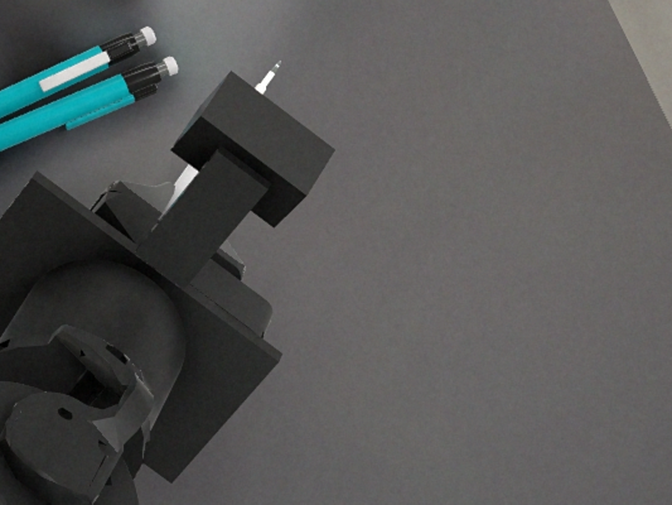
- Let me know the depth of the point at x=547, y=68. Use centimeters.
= 101.5
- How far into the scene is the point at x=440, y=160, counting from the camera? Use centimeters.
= 100.1
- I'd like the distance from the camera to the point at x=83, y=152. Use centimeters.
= 99.4
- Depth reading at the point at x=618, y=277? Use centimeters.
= 99.0
